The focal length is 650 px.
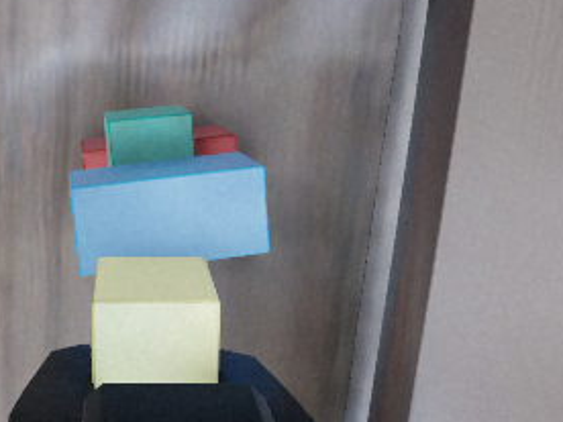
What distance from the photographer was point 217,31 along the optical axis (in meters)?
0.273

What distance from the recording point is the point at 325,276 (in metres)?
0.319

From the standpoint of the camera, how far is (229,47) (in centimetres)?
27.7

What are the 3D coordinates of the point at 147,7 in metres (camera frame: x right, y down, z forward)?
(-0.055, -0.085, 0.261)

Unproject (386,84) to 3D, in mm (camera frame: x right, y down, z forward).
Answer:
(44, -57, 304)

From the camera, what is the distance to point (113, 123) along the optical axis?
212 mm

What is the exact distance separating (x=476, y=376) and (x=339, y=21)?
6.28 inches

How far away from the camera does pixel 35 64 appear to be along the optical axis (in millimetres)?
252

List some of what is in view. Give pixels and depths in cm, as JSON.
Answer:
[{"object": "blue cuboid", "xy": [123, 219], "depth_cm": 19.3}, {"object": "green cuboid", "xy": [151, 141], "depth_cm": 21.8}]

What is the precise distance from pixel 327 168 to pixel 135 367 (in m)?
0.176

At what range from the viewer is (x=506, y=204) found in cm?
18.2

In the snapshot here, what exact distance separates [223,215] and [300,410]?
0.244 ft

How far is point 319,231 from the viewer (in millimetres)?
312

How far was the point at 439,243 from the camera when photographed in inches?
7.07
